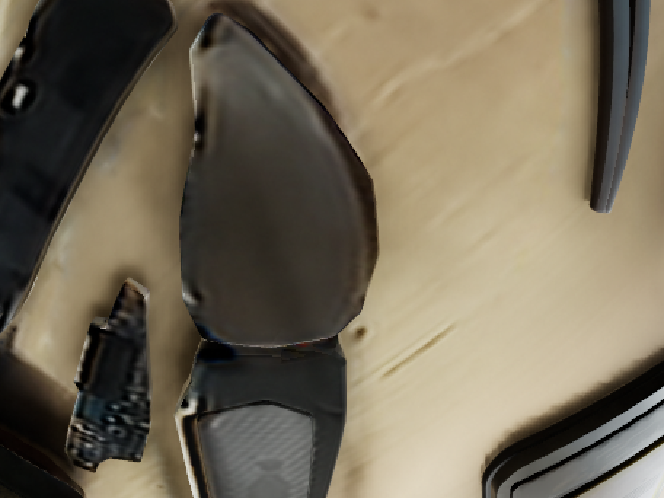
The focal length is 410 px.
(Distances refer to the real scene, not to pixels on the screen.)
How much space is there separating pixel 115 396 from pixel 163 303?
19 mm

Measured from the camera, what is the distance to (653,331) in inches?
2.88

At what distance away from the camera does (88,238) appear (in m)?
0.050

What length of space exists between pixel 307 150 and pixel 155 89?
0.069ft

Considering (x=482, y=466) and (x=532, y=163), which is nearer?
(x=532, y=163)

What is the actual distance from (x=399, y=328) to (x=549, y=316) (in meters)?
0.029

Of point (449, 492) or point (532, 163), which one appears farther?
point (449, 492)

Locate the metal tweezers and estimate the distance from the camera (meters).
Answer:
[616,21], 0.045 meters

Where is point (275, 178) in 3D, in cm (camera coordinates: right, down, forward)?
(-0.6, -0.8, 4.7)

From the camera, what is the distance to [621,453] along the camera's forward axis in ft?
0.250

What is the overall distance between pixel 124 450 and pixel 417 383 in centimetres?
5.4

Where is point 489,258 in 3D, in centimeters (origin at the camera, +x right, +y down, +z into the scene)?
(2.4, 0.1, 6.0)

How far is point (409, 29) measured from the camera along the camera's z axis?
4.7 centimetres

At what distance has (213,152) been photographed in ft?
0.148

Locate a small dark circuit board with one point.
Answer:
[111,353]

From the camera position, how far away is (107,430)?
0.059m

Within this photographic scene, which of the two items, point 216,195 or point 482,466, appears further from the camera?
point 482,466

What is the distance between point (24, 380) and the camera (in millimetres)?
57

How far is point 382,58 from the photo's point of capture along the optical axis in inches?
1.91
